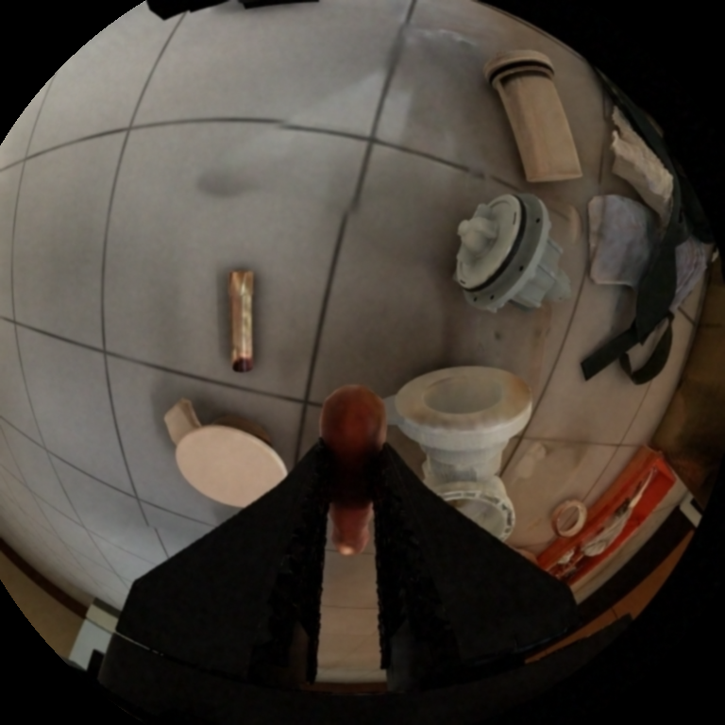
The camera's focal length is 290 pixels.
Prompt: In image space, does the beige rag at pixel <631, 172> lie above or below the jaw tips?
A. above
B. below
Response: A. above

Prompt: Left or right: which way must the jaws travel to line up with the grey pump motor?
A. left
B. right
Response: B. right

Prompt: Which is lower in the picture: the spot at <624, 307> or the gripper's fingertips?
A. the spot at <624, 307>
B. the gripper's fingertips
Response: B. the gripper's fingertips

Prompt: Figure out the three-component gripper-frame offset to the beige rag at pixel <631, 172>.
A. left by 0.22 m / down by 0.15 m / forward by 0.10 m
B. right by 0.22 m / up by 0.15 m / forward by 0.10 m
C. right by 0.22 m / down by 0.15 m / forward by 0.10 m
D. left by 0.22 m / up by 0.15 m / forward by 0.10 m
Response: B. right by 0.22 m / up by 0.15 m / forward by 0.10 m

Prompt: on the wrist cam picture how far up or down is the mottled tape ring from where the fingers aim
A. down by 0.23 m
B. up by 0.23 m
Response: A. down by 0.23 m

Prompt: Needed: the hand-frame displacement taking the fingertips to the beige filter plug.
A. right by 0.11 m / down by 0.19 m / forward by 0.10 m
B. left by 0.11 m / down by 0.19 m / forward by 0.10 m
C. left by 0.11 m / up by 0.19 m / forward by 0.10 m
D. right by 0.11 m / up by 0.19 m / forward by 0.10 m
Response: D. right by 0.11 m / up by 0.19 m / forward by 0.10 m

